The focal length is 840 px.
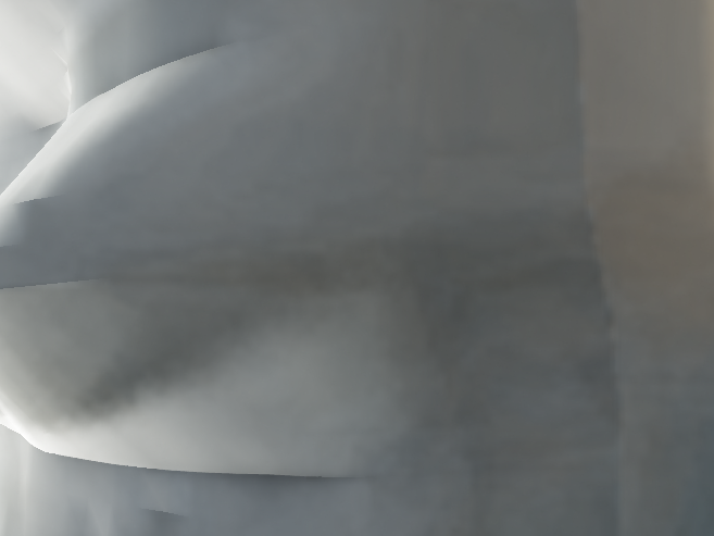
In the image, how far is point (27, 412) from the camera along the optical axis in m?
0.07

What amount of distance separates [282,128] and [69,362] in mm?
23

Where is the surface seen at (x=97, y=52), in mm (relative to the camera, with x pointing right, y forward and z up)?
(-20, 66, 17)

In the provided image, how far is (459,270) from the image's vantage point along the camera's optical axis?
1.98 inches

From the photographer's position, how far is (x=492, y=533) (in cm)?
5.0

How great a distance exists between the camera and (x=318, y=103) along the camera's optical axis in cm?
5.0

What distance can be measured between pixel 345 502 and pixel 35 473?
3.2 centimetres

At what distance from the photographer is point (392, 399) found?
0.170ft

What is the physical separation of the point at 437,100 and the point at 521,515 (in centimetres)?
2.6

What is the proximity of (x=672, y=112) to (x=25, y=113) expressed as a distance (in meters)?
0.07

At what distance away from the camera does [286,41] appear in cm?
5.2

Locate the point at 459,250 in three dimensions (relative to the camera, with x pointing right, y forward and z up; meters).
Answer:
(0.006, 0.050, 0.001)

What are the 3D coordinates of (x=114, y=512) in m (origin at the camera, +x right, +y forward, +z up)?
(-0.018, 0.062, -0.018)

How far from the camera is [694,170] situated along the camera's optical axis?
0.187 ft

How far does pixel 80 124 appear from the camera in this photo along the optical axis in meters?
0.06

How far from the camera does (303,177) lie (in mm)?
50

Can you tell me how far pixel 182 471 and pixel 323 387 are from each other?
0.01 m
